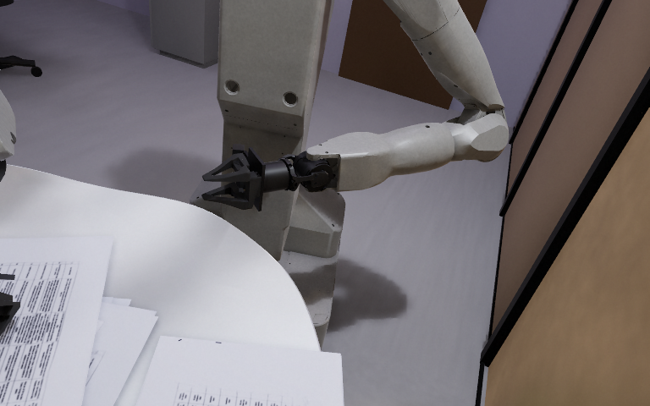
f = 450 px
[INFO] distance from camera to pixel [387, 382]: 4.5 feet
[INFO] less depth (pixel [334, 342] vs pixel [459, 82]): pixel [459, 82]
[INFO] Distance (pixel [479, 353], pixel [399, 332]): 0.9 feet
